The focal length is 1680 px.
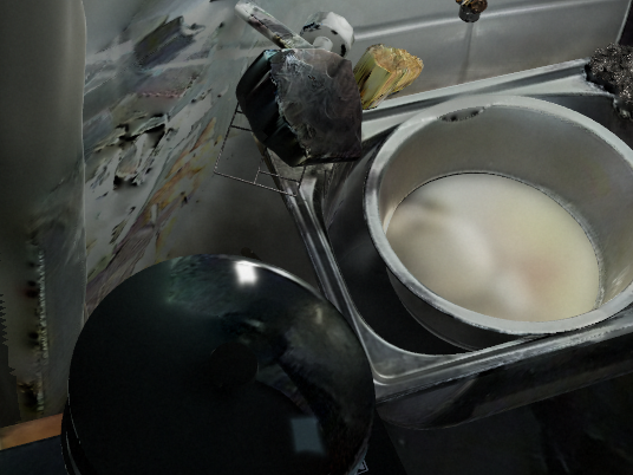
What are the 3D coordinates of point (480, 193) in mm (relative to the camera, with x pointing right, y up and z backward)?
(211, 57, -2162)

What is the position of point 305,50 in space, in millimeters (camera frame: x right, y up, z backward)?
(-12, 208, -1865)

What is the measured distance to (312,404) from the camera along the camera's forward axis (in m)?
1.435

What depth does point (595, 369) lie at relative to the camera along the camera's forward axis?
6.742ft

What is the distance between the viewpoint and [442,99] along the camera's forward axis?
2.123 meters

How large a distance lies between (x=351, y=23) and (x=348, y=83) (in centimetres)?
19.5

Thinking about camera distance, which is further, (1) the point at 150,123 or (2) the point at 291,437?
(1) the point at 150,123

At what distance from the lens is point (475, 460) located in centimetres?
270.8

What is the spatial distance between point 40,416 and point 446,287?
51.8 centimetres

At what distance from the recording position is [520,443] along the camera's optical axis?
273.7 cm

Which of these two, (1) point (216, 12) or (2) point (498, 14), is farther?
(2) point (498, 14)

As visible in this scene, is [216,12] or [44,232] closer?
[44,232]

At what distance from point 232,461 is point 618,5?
1.015 metres

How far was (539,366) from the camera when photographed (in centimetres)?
199.2

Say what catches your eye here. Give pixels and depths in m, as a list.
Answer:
- yellow cloth (379, 63): 1.865 m
- dark pot lid (236, 344): 1.411 m
- steel wash basin (519, 206): 2.159 m

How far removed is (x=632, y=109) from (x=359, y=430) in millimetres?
869

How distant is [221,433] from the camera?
1.401m

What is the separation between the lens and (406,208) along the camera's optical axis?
6.982ft
